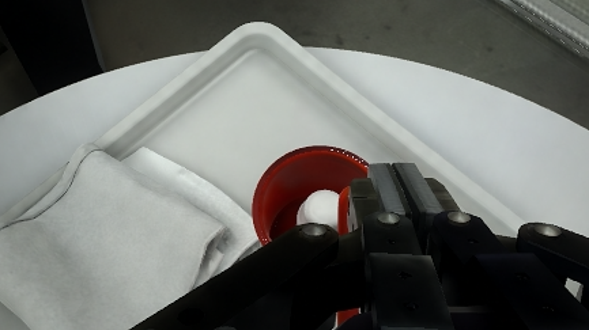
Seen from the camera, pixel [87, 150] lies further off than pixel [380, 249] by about 296 mm.
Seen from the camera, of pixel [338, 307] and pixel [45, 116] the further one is pixel [45, 116].
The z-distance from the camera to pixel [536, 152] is 459 mm.
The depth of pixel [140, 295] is 372 mm.
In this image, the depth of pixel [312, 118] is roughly 465 mm.
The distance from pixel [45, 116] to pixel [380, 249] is 447 mm.
